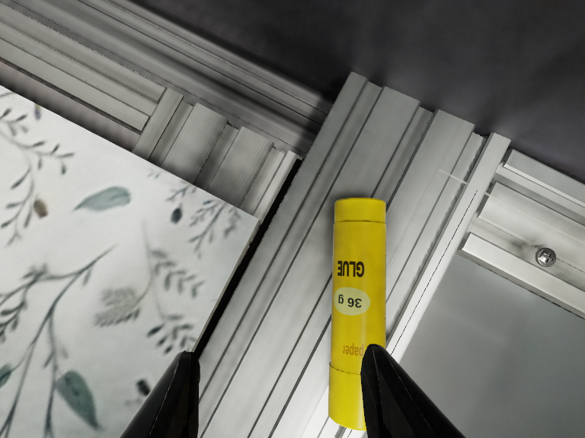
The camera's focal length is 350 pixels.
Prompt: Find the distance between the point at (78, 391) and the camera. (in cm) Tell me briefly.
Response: It's roughly 16.9 cm from the lens.

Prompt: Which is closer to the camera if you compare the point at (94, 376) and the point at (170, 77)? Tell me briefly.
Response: The point at (94, 376) is in front.

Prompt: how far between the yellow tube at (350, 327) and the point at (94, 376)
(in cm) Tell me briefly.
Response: Looks like 12.9 cm.

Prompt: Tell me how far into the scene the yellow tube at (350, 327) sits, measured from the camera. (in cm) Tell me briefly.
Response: The camera is 15.1 cm from the yellow tube at (350, 327).

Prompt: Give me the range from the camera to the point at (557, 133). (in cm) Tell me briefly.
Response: About 15.5 cm.

